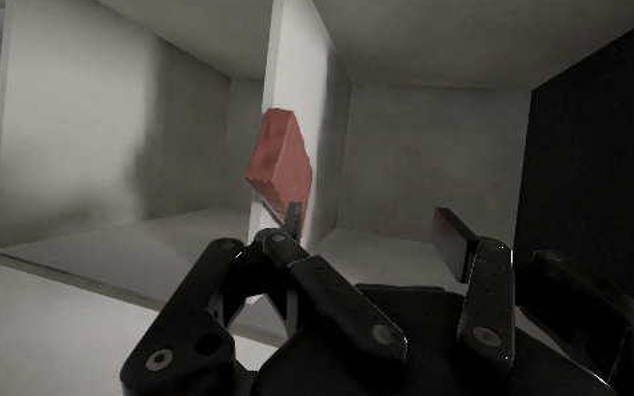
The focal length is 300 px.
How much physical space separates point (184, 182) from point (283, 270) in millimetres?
627

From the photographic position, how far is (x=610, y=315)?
0.300 ft

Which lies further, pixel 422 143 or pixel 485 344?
pixel 422 143

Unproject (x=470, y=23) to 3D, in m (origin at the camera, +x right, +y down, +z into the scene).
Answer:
(0.196, -0.227, 0.357)

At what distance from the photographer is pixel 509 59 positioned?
1.483 feet

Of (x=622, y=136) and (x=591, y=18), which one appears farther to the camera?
(x=622, y=136)

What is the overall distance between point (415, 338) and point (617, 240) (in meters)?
0.413

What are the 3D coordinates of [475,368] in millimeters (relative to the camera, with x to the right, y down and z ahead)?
(36, 38, 72)

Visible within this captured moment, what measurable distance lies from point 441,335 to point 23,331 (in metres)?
0.435

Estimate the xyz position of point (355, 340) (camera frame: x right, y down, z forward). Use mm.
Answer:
(9, 32, 74)

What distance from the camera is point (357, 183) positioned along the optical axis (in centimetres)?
70.1

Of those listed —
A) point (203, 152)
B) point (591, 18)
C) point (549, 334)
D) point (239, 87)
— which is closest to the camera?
point (549, 334)

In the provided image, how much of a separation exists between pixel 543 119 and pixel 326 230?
45.6 cm

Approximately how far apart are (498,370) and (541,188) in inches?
23.00

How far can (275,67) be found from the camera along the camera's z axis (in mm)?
277

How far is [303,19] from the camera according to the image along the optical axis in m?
0.323

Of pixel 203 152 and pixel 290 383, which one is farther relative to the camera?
pixel 203 152

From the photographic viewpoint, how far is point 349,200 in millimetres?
710

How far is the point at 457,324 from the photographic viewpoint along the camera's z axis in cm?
8.7

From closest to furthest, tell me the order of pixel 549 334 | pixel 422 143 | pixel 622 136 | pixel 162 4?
1. pixel 549 334
2. pixel 622 136
3. pixel 162 4
4. pixel 422 143

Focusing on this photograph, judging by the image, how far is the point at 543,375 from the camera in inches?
2.91

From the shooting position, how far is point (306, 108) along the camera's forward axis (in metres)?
0.380

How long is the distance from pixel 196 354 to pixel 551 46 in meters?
0.540
